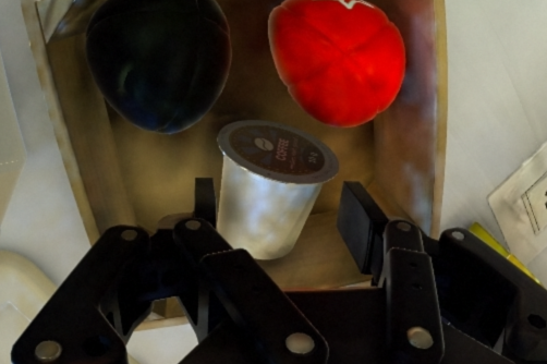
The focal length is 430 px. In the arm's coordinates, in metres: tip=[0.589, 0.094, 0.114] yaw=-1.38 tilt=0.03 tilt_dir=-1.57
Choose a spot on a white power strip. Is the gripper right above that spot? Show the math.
White power strip: at (529, 217)
Spot straight below the gripper: (265, 171)
Offset right in the picture ≈ 0.185 m
Offset up in the picture ≈ -0.030 m
Picture right, in the arm's axes = (cos(yaw), sin(yaw)) = (cos(-1.38), sin(-1.38)) = (0.190, -0.982)
Picture up, in the arm's axes = (-sin(yaw), cos(yaw)) = (0.982, 0.190)
Move = offset right × picture right + offset up × picture up = 0.185 × (0.190, -0.982) + (-0.030) × (0.982, 0.190) = (0.006, -0.187) m
New position = tip + move = (0.589, 0.094) + (0.006, -0.187) = (0.595, -0.093) m
Length of the move = √(0.006² + (-0.187)²) = 0.187 m
Lined up (within 0.02 m)? 0.187 ≥ 0.02, so no
